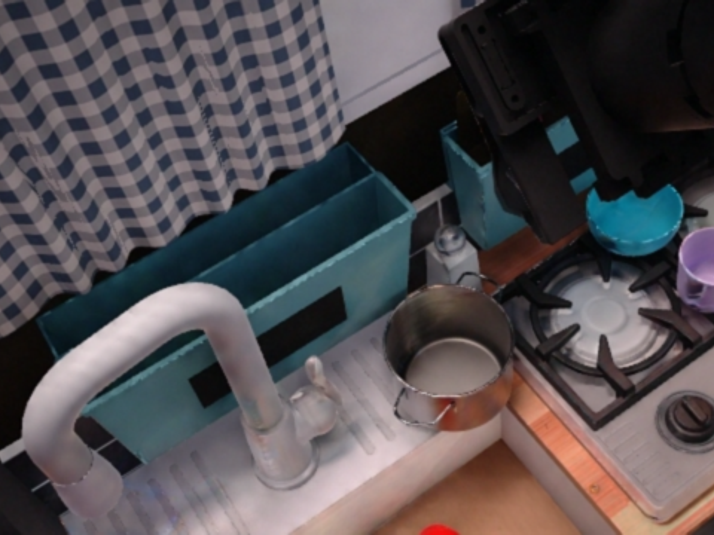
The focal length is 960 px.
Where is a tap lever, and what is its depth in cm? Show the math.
Pixel: (310, 403)
Opposite edges: (296, 409), (333, 385)
Size in pixels = √((333 - 296)² + (409 - 385)²) = 44 px
Actual size ≈ 3.1 cm
Distance from the camera = focal length · actual size / size in pixels = 960 · 3.1 / 44 = 67.6 cm
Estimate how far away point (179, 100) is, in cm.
50.1
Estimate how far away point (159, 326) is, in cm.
51.1
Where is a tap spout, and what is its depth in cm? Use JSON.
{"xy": [107, 347], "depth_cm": 50.1}
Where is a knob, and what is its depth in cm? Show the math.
Pixel: (692, 416)
Opposite edges: (691, 395), (691, 444)
Size in pixels = 444 - 395 = 49 px
Actual size ≈ 3.4 cm
Distance from the camera = focal length · actual size / size in pixels = 960 · 3.4 / 49 = 66.6 cm
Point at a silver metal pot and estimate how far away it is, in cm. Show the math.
Pixel: (444, 363)
Opposite edges: (439, 285), (463, 430)
Size in pixels = √((463 - 439)² + (430 - 285)²) = 147 px
Actual size ≈ 10.8 cm
Distance from the camera = focal length · actual size / size in pixels = 960 · 10.8 / 147 = 70.5 cm
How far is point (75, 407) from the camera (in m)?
0.500
